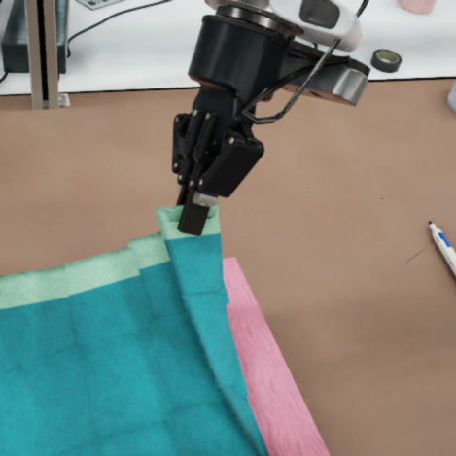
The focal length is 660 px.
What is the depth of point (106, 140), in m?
0.991
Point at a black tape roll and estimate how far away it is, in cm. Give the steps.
Pixel: (379, 53)
Endpoints: (372, 56), (400, 65)
Apparent size = √((400 − 372)² + (65 − 56)²) = 29 px
Actual size ≈ 5.5 cm
Distance = focal length × actual size ÷ apparent size = 660 × 5.5 ÷ 29 = 125.2 cm
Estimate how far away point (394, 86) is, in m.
1.200
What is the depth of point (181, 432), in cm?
56.5
